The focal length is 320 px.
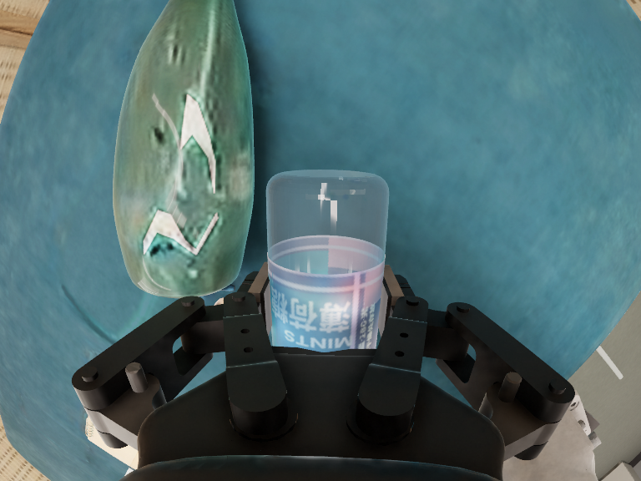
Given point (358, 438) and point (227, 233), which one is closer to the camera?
point (358, 438)

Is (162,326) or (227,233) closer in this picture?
(162,326)

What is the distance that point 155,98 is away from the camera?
0.137 m

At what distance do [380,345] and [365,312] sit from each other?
4.6 cm

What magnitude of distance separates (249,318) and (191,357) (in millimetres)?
37

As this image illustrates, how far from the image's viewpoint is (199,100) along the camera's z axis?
0.144 metres

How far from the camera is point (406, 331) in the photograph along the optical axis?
85mm

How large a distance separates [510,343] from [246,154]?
159mm

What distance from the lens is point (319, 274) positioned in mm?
114

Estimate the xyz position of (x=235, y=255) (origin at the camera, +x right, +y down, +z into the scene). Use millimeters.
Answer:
(-51, 9, 186)

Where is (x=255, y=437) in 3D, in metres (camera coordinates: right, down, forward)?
(-0.013, 0.040, 0.055)

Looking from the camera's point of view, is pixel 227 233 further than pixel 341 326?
Yes

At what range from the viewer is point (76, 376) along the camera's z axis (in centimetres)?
6.3

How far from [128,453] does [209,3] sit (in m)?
0.531

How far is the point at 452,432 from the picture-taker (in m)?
0.055

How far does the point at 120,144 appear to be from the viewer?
5.90 inches

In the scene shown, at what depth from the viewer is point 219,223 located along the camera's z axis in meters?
0.165
